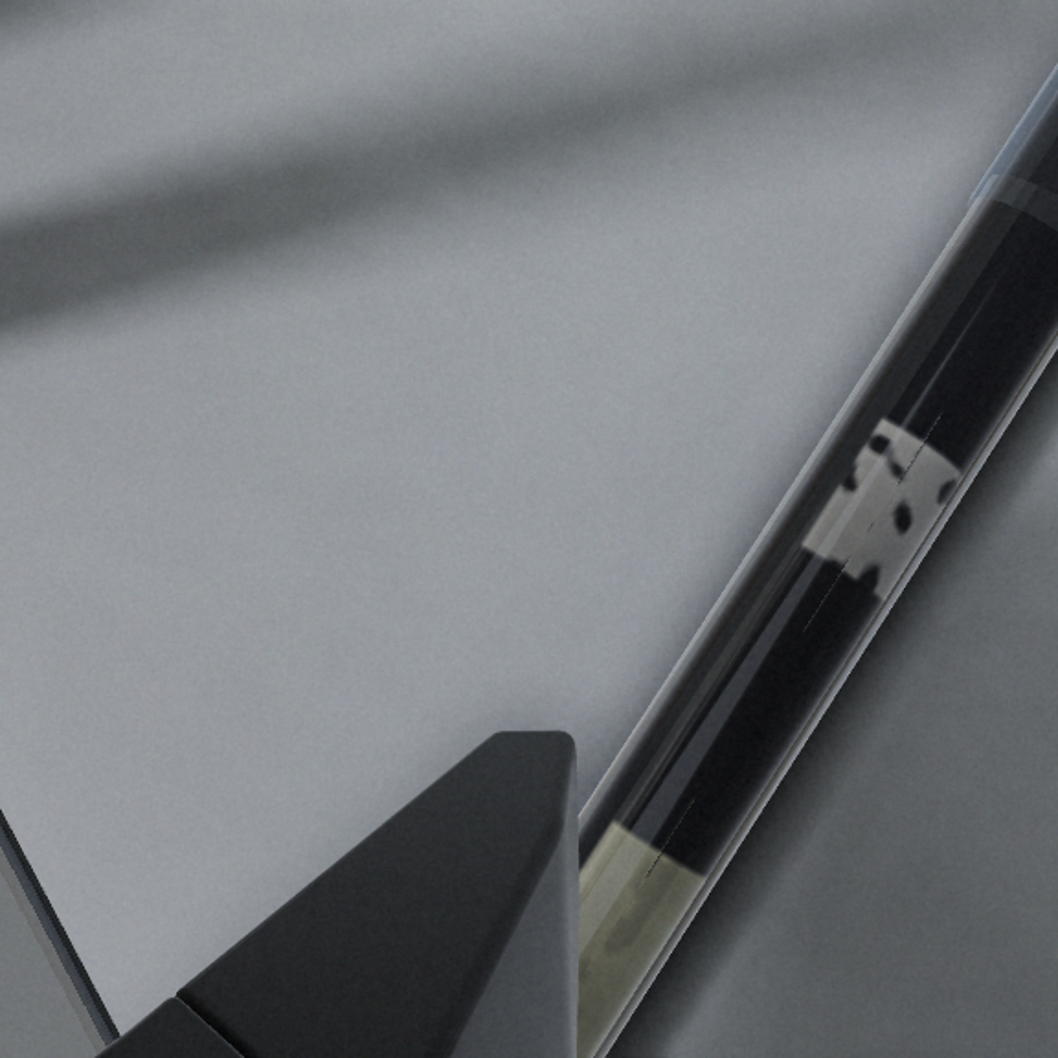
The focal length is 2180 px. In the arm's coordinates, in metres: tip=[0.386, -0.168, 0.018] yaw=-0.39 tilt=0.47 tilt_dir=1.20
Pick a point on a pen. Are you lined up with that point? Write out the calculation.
Pen: at (735, 682)
Spot straight below the gripper: (812, 802)
Offset right in the image ≈ -0.005 m
Offset up in the image ≈ 0.008 m
Image right, in the arm's axes = (cos(yaw), sin(yaw)) = (cos(-0.39), sin(-0.39)) = (0.925, -0.380)
Image up, in the arm's axes = (-sin(yaw), cos(yaw)) = (0.380, 0.925)
Move = offset right * image right + offset up * image up = -0.005 * (0.925, -0.380) + 0.008 * (0.380, 0.925) = (-0.002, 0.009) m
New position = tip + move = (0.386, -0.168) + (-0.002, 0.009) = (0.384, -0.159) m
Distance to move = sqrt((-0.002)^2 + 0.009^2) = 0.009 m
Lined up (within 0.02 m)? 0.009 < 0.02, so yes
